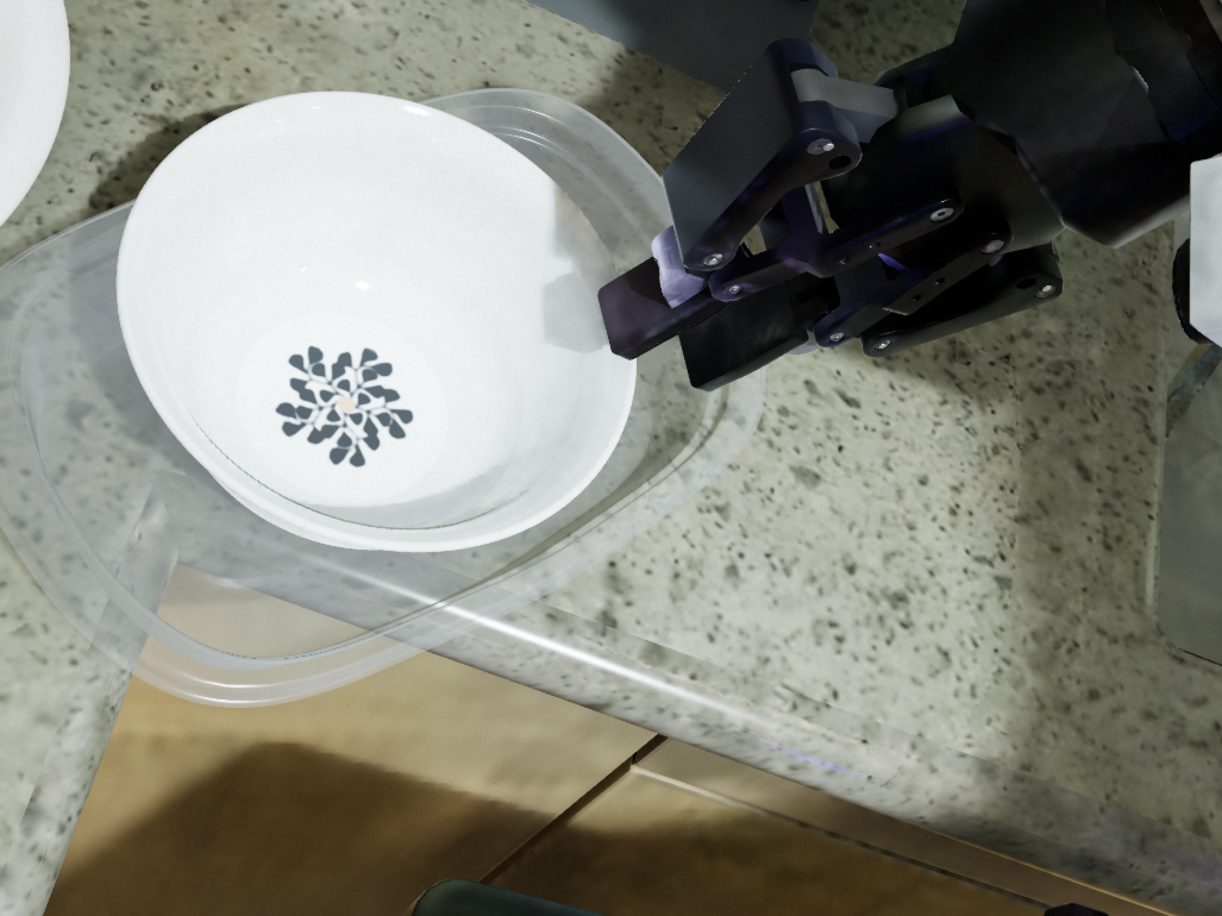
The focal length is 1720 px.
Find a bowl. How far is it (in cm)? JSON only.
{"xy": [277, 281], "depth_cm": 52.8}
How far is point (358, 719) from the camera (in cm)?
65.5
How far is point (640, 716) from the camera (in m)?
0.543
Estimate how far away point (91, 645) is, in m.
0.477
